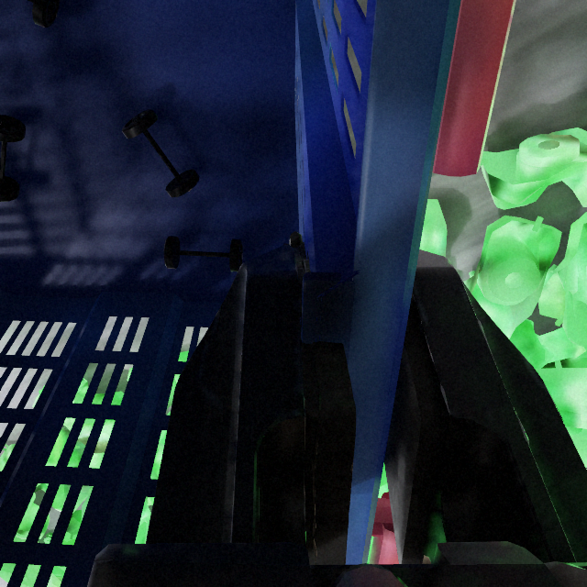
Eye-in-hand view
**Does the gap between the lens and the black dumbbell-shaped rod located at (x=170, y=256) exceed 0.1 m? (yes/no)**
Yes.

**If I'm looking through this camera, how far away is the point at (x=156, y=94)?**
0.197 m.

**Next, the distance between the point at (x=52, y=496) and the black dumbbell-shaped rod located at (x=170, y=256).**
0.089 m.

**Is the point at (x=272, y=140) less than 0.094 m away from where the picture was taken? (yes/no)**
No.

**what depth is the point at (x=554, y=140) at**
0.226 m.

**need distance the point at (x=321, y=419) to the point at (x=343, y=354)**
0.009 m.

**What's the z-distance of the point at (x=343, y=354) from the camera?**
0.063 m.

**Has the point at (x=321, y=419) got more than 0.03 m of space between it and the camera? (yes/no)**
Yes.

